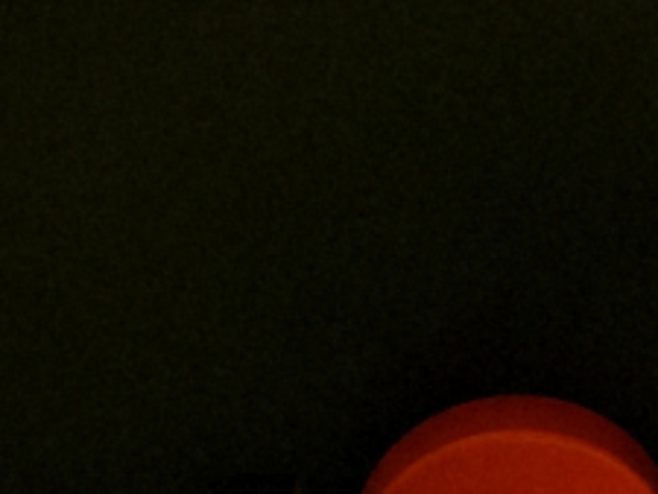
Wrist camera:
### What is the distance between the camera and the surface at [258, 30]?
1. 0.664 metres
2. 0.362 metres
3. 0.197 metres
3

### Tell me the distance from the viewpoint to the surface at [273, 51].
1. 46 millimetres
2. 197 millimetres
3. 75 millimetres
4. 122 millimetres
2

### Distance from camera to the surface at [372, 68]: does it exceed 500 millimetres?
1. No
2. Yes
1

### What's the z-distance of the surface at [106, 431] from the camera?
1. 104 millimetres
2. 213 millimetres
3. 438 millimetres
2

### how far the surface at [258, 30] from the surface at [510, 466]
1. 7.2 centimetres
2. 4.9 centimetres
2

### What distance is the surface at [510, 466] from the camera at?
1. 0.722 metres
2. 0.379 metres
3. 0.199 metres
3

